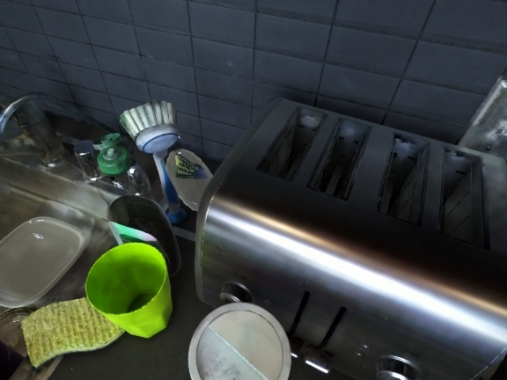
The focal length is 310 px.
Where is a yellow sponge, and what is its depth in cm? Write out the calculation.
Pixel: (68, 335)
Opposite edges: (64, 301), (79, 351)
Size in pixels = √((79 - 64)² + (351 - 301)²) = 52 px
Actual size ≈ 6.8 cm
Distance = focal length · actual size / size in pixels = 310 · 6.8 / 52 = 40.5 cm
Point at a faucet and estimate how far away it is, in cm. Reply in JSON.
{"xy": [1, 100], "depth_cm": 48.3}
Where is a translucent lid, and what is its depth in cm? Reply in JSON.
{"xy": [60, 245], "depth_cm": 61.2}
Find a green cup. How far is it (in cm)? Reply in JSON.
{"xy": [113, 288], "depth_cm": 39.2}
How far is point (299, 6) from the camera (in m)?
0.379
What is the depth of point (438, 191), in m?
0.304
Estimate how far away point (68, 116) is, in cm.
71.0
